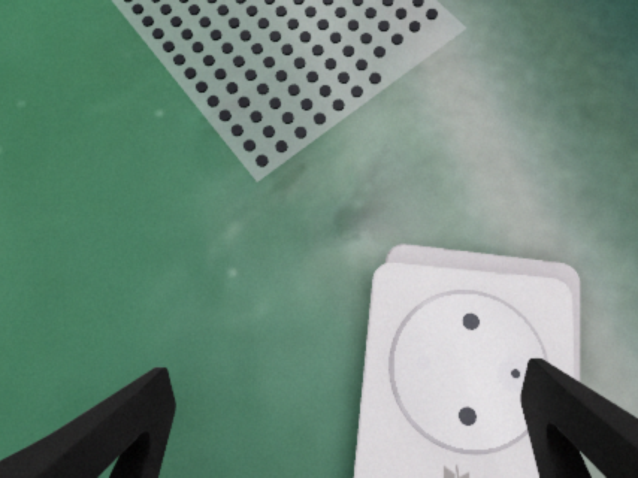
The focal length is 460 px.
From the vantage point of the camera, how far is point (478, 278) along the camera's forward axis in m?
0.16

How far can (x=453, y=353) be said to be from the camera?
0.511ft

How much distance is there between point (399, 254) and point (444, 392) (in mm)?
51

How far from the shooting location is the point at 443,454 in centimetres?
14.9

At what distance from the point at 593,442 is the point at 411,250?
0.327 ft

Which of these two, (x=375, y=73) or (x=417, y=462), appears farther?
(x=375, y=73)

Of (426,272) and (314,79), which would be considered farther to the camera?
(314,79)

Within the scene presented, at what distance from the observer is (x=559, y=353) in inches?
6.04

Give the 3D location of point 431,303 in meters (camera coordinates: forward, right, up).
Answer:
(0.161, 0.040, -0.023)

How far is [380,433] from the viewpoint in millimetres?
153

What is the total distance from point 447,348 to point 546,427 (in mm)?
59

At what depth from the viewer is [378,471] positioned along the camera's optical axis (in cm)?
15.0

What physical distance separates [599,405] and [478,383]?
74 millimetres

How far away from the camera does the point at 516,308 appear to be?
15.9cm

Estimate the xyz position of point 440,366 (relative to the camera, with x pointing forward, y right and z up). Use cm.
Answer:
(15.5, 4.2, -4.4)

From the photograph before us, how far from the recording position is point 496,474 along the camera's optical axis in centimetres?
14.6
